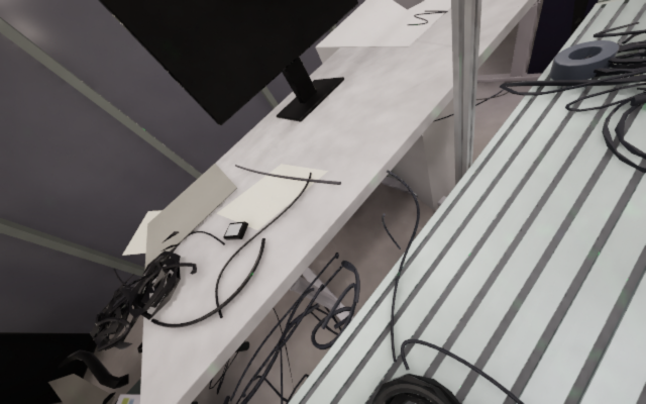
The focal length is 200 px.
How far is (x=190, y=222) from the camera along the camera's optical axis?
1.738 ft

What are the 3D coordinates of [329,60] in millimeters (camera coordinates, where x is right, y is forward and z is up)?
(26, 816, 567)

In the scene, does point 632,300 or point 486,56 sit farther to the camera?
point 486,56

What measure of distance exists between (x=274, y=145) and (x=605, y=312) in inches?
24.70

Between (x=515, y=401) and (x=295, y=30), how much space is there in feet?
2.469

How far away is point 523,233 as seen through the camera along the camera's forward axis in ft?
0.900

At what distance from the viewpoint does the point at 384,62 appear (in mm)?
570

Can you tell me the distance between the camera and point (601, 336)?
199 millimetres

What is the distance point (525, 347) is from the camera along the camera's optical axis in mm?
212

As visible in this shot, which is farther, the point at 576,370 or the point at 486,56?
the point at 486,56

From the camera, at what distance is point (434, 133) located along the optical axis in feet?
2.598

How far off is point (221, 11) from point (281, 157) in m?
0.317

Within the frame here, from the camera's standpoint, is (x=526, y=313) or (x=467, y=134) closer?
(x=526, y=313)

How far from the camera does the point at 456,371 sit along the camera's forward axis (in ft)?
0.739

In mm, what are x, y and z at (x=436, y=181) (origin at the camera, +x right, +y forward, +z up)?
(539, 969, 98)

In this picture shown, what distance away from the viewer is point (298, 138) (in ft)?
1.767

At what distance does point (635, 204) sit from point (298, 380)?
46.05 inches
